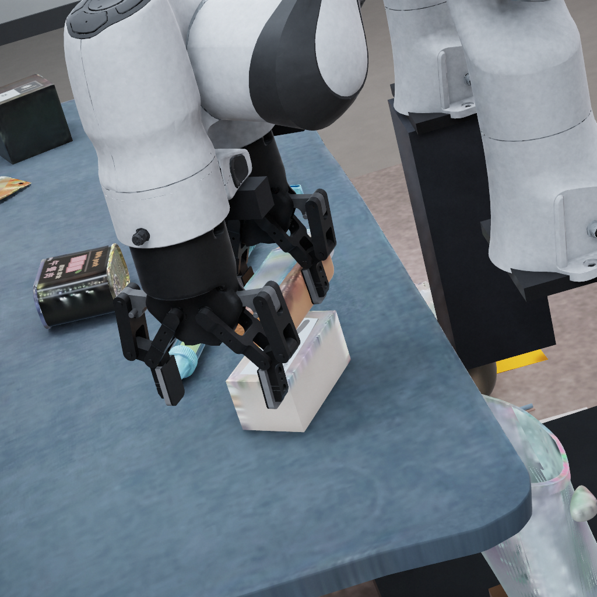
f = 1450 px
**Question:** What depth does the camera see the orange spout pouch located at (7, 187) at, in m?
**Answer:** Depth: 2.0 m.

**Question:** Which is closest to the camera between pixel (504, 222) and pixel (529, 312)?
**Answer:** I'd say pixel (504, 222).

**Question:** Find the distance between the black box located at (38, 99) and the camera. I need it in m.
**Answer:** That's 2.1 m.

